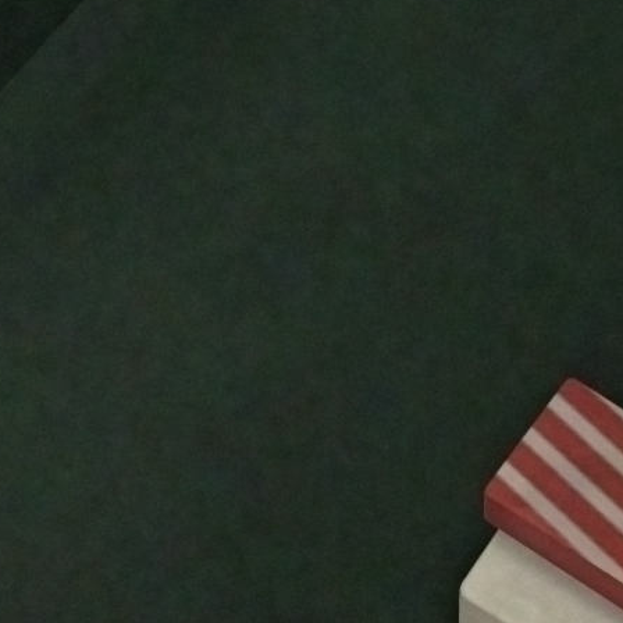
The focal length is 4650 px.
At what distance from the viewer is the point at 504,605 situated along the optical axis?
0.690m

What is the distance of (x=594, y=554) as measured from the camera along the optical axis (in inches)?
26.86

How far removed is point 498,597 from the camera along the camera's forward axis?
0.690 metres

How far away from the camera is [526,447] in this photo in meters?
0.692

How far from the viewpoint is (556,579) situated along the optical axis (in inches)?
27.20

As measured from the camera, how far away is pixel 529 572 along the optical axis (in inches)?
27.24

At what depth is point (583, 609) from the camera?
688 mm

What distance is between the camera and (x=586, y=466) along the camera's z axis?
2.262ft
